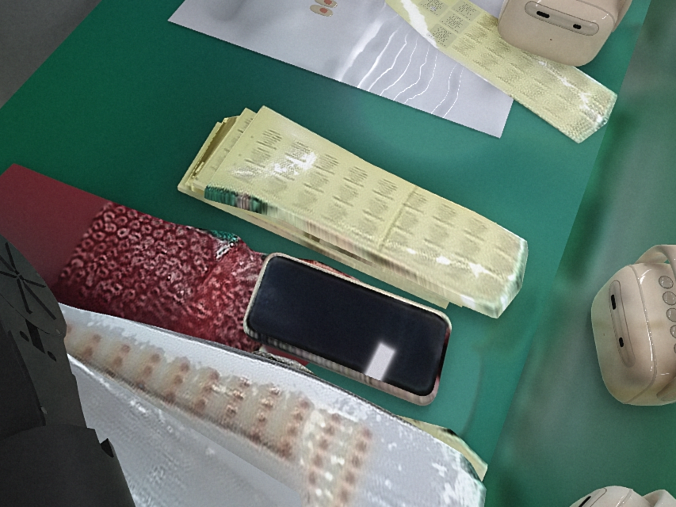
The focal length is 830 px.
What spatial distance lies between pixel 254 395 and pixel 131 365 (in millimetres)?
98

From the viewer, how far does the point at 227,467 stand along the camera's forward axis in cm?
59.4

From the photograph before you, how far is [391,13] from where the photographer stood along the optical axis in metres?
0.860

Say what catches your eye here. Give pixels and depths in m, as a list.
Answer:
- black phone (364, 338): 0.680 m
- yellow label sheet (586, 105): 0.826 m
- white sheet (380, 59): 0.831 m

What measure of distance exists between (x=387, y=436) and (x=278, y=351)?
0.115 m

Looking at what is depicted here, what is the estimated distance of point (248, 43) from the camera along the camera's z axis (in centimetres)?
82.5

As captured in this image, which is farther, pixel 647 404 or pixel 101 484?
pixel 647 404

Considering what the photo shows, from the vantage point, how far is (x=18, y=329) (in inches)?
14.21

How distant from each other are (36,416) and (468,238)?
457 mm

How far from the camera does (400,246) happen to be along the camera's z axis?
27.69 inches

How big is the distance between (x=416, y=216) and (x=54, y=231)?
12.19 inches

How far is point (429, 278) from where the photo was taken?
2.283 ft

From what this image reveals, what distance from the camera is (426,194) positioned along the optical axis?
73.0 cm

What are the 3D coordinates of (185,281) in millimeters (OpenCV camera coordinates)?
(-129, 24, 702)

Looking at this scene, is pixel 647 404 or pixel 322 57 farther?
pixel 322 57

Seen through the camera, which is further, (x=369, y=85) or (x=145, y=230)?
(x=369, y=85)

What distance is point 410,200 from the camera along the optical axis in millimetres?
722

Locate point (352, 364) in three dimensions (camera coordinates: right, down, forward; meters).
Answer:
(0.011, 0.089, 0.668)
